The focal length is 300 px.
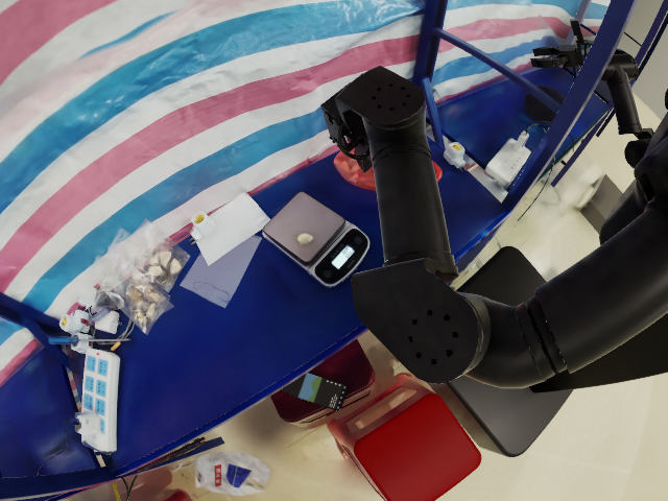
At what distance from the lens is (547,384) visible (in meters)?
0.695

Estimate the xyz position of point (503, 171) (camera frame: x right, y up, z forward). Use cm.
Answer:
(43.3, 20.1, 66.3)

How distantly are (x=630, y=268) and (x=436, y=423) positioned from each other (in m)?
0.682

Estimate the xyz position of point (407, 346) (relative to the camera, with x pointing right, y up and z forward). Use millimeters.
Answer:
(60, -78, 233)

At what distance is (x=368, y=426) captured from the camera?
72.4 cm

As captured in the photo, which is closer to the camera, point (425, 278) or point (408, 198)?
point (425, 278)

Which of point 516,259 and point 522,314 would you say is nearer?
point 522,314

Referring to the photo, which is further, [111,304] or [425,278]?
[111,304]

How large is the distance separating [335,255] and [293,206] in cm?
13.9

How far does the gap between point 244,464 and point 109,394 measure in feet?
2.480

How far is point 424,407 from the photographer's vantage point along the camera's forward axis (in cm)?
68.4

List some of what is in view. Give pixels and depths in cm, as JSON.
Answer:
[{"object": "red stool", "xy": [430, 454], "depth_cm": 62.5}, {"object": "white sack", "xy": [251, 478], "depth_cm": 92.1}, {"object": "filled zip bag", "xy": [164, 269], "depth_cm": 57.1}, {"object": "white power strip", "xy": [99, 383], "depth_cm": 45.3}]

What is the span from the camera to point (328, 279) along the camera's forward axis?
22.24 inches

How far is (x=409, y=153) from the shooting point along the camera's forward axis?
318mm

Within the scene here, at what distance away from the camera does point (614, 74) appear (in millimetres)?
452

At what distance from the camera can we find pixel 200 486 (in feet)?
2.984

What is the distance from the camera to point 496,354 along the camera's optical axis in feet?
0.691

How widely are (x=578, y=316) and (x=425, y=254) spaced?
0.508 feet
